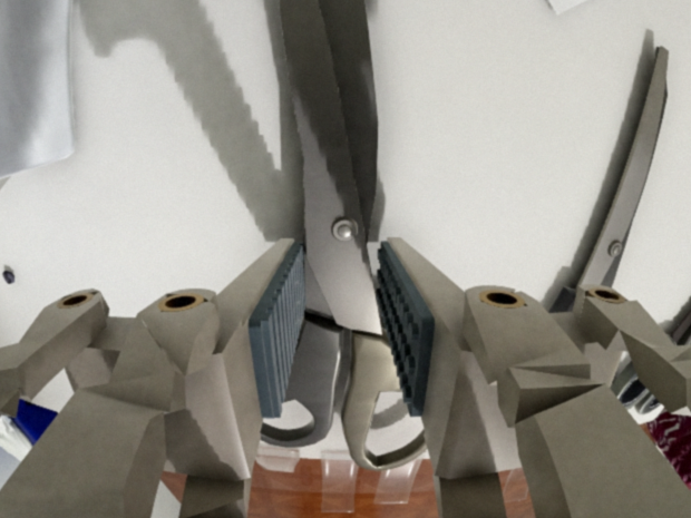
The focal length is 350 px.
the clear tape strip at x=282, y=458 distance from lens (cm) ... 17.6
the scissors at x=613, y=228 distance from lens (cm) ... 10.1
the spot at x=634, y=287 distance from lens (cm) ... 12.2
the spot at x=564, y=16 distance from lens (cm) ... 7.4
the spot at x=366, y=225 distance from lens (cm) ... 9.2
